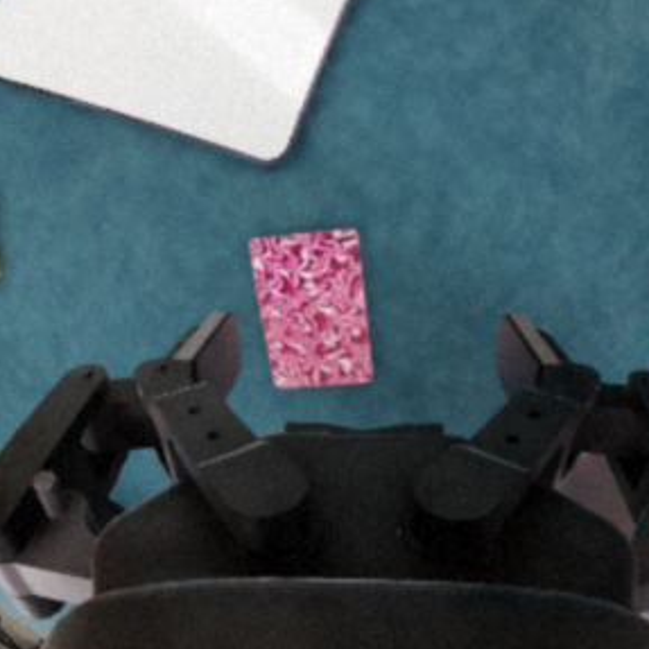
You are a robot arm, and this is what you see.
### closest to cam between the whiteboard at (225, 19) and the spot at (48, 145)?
the whiteboard at (225, 19)

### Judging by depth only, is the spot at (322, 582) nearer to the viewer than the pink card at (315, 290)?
yes

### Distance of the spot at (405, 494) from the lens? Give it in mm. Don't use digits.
seventy millimetres

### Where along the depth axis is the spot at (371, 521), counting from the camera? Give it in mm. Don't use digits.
sixty-five millimetres

